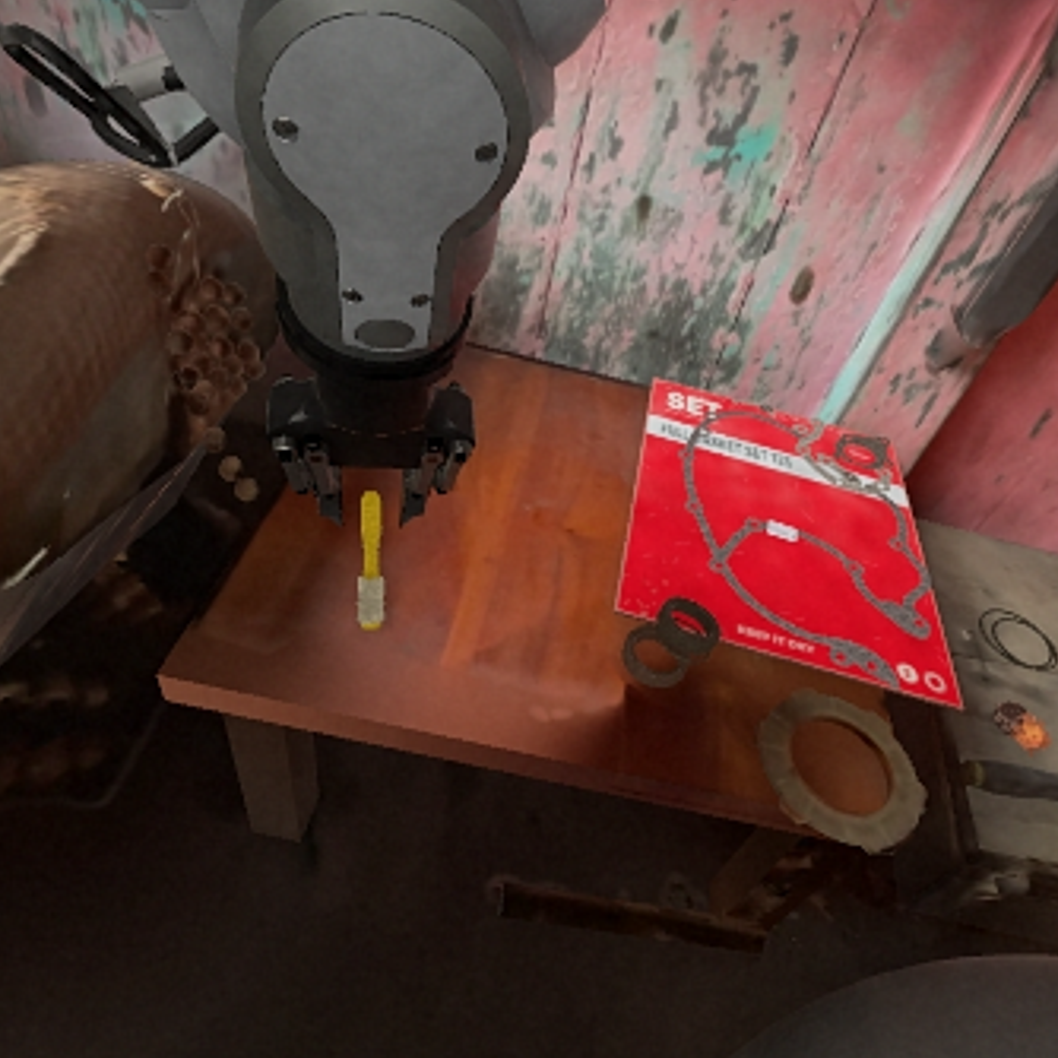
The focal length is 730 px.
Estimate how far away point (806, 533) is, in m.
0.56
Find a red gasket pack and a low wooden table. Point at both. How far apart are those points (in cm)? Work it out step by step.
Red gasket pack: pixel (701, 521), depth ≈ 54.6 cm
Low wooden table: pixel (536, 571), depth ≈ 48.5 cm
Offset across the image ≈ 12.6 cm
Depth offset = 54.6 - 48.5 = 6.1 cm
Distance = √(offset across the image² + depth offset²) = √(12.6² + 6.1²) = 14.0 cm
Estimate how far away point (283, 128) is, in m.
0.14
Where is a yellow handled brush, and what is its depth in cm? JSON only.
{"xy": [365, 593], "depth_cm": 42.9}
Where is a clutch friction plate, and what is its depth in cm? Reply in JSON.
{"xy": [777, 723], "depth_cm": 42.9}
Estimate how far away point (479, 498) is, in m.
0.53
